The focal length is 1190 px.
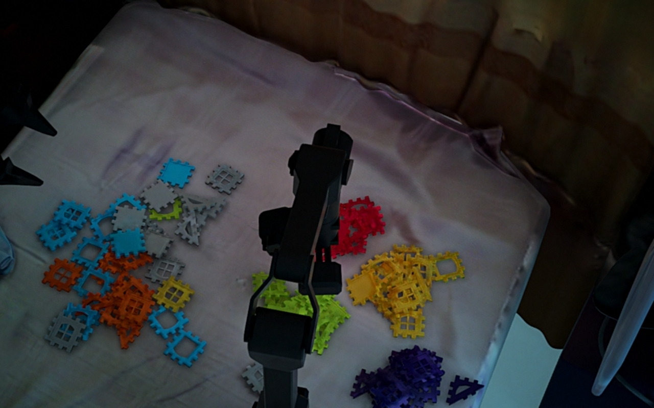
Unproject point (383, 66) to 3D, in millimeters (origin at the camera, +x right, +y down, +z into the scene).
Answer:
(100, -244, 2105)

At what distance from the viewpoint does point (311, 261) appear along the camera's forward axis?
143.7cm

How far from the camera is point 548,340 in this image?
94.99 inches

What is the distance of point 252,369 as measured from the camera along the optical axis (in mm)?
1819

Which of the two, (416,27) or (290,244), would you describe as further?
(416,27)

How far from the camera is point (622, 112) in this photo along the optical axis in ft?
6.073

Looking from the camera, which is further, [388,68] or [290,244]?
[388,68]

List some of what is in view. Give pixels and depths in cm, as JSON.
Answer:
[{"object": "grey tile", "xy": [224, 168], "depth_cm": 204.5}, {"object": "blue solid tile", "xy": [178, 172], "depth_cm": 203.9}, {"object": "blue window tile", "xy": [70, 223], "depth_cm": 196.1}]

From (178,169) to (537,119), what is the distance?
61.4cm

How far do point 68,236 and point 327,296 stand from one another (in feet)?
1.435

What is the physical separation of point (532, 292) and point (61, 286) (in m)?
0.947

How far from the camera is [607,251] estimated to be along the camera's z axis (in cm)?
209.9

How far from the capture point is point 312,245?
1459mm

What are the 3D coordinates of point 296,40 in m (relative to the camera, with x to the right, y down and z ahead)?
(-0.056, -0.299, 2.180)

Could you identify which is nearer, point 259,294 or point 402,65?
point 259,294

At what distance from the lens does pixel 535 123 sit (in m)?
2.005

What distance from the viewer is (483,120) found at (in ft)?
6.802

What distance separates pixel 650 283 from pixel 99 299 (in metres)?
0.862
